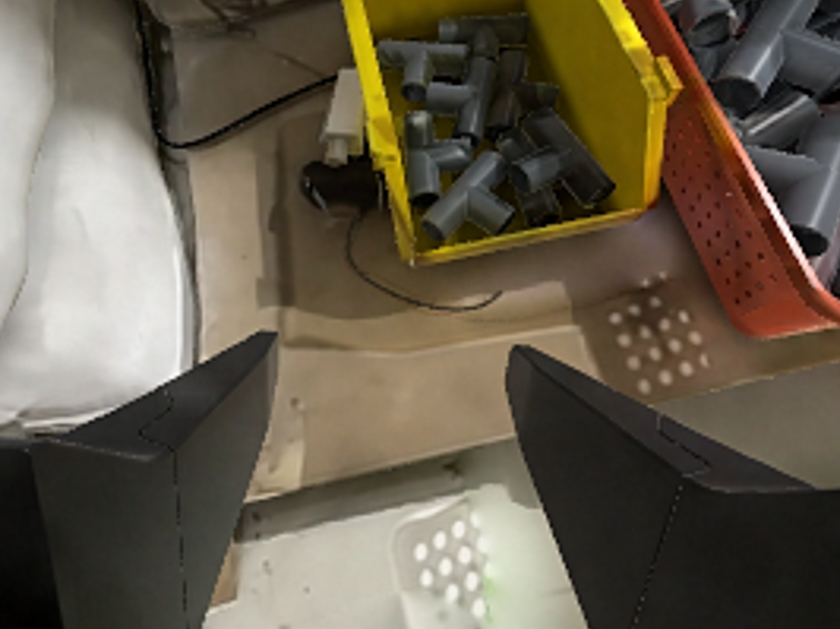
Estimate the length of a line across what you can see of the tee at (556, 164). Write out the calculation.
Real span ~ 4.2 cm
Edge pixels: (524, 193), (580, 145)
Span in the image = sqrt((580 - 524)**2 + (193 - 145)**2) = 74 px
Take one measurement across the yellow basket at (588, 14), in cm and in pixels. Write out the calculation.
Real span ~ 14.7 cm
Edge pixels: (363, 100), (644, 42)
Span in the image = sqrt((644 - 363)**2 + (100 - 42)**2) = 287 px
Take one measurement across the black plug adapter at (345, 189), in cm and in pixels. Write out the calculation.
Real span ~ 4.8 cm
Edge pixels: (309, 189), (382, 189)
Span in the image = 382 - 309 = 73 px
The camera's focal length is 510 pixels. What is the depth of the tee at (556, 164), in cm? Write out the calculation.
Distance from the camera = focal length * real span / span in the image = 510 * 4.2 / 74 = 28.9 cm
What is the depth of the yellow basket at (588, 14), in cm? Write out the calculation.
Distance from the camera = focal length * real span / span in the image = 510 * 14.7 / 287 = 26.1 cm
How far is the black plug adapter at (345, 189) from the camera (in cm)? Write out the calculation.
Distance from the camera = focal length * real span / span in the image = 510 * 4.8 / 73 = 33.5 cm
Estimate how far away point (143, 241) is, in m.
0.36
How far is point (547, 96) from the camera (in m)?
0.34
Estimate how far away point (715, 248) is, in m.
0.28
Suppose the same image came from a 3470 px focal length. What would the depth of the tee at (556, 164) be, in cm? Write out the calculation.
Distance from the camera = focal length * real span / span in the image = 3470 * 4.2 / 74 = 196.9 cm
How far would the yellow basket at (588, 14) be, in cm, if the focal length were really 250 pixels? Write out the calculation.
Distance from the camera = focal length * real span / span in the image = 250 * 14.7 / 287 = 12.8 cm
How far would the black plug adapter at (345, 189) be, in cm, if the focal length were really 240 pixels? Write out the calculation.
Distance from the camera = focal length * real span / span in the image = 240 * 4.8 / 73 = 15.8 cm
